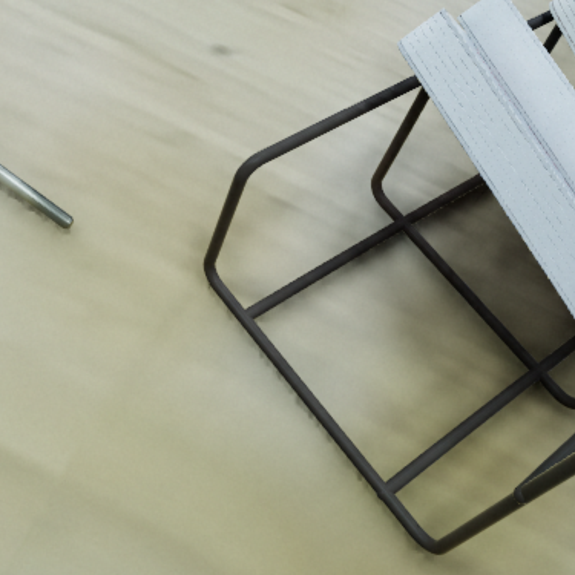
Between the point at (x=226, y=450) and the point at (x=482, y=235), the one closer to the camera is the point at (x=226, y=450).
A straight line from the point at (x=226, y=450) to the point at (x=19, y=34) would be 0.152m long.
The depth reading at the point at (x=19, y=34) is 0.288m.
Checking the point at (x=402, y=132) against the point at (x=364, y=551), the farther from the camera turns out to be the point at (x=402, y=132).
